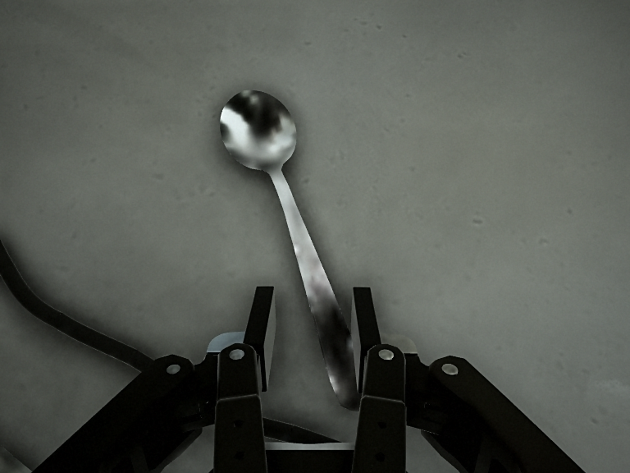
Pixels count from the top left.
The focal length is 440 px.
From the viewpoint of this photo, the metal spoon near (252, 120) is 8.8 inches away.
The distance separating the metal spoon near (252, 120) and the spot at (523, 459) is roughly 7.2 inches.
The z-distance from the camera to the spot at (523, 459) is 4.1 inches.
Measured from the camera, the spot at (525, 132) is 8.8 inches away.
The real-world distance between the spot at (548, 458) and the spot at (244, 466) is approximately 2.8 inches.
Seen from the camera, the spot at (548, 458) lies at a depth of 4.1 inches.
